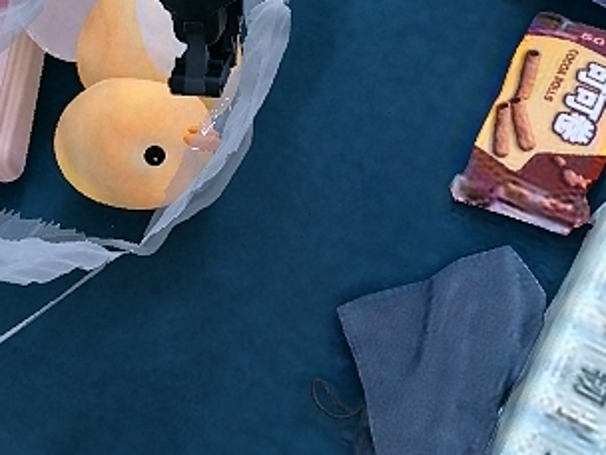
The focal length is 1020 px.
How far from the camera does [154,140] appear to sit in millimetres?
639

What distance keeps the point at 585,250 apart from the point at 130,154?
30.9 cm

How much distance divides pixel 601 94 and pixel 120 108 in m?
0.336

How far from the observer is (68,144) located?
2.129ft

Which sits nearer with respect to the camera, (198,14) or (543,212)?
(198,14)

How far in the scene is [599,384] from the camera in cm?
63.1

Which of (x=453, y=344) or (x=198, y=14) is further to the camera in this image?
(x=453, y=344)

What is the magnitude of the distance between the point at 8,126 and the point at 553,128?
14.74 inches

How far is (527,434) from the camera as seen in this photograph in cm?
62.4

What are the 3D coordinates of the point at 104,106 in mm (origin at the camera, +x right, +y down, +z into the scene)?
(-126, -76, 643)

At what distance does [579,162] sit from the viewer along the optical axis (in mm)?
709

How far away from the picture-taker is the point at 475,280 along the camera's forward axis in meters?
0.695

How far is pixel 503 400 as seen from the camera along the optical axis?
2.188 feet

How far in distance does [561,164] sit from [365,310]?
0.169 meters

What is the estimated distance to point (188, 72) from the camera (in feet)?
1.609

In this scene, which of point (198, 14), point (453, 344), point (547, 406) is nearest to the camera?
point (198, 14)

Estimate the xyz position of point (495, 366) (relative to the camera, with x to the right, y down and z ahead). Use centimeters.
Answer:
(12.7, 9.1, 67.4)

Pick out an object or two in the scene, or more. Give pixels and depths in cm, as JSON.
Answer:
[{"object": "brown snack package", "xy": [517, 178], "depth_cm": 71.0}]
